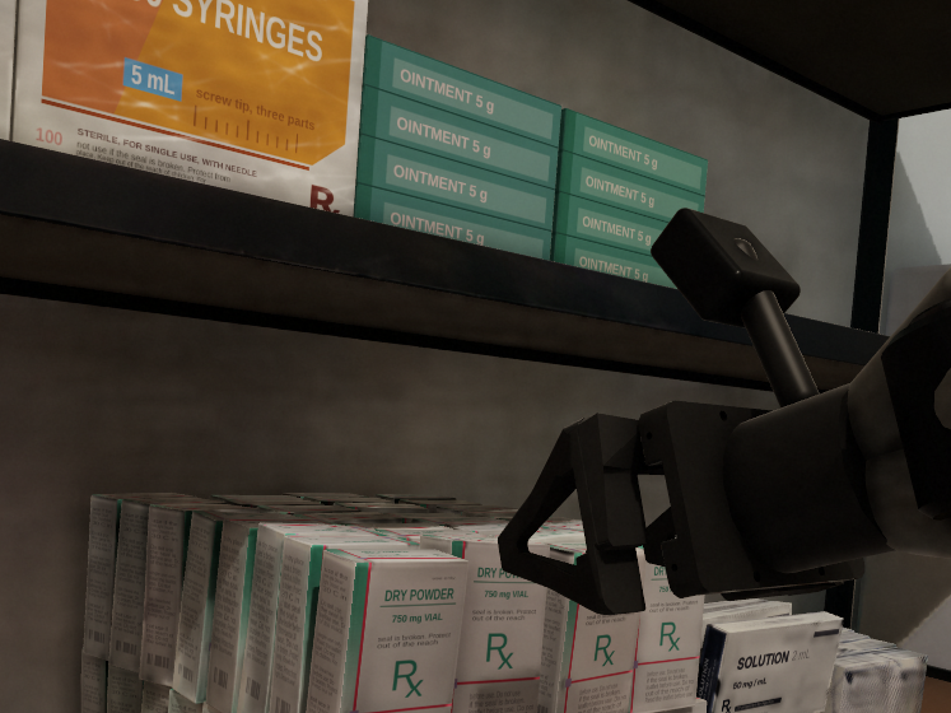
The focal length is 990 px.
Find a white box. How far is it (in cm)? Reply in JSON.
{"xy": [360, 698], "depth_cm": 47.6}
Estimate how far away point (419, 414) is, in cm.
90.5
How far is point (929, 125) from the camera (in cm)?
146.4
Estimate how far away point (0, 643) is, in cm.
68.9
